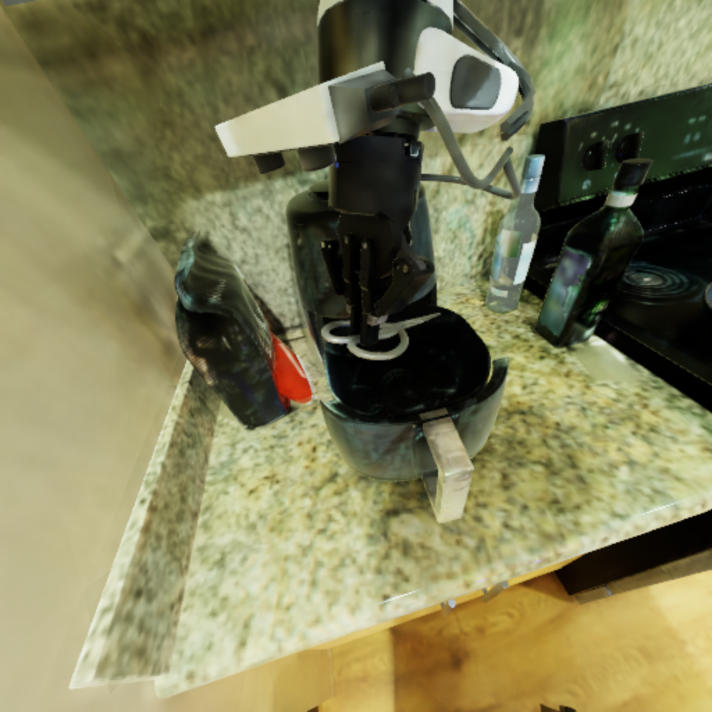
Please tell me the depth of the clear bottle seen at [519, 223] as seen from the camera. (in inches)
20.7 in
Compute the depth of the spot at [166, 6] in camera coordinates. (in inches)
14.8 in
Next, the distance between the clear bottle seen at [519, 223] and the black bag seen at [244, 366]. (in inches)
23.0 in
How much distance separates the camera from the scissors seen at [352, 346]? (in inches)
10.6 in
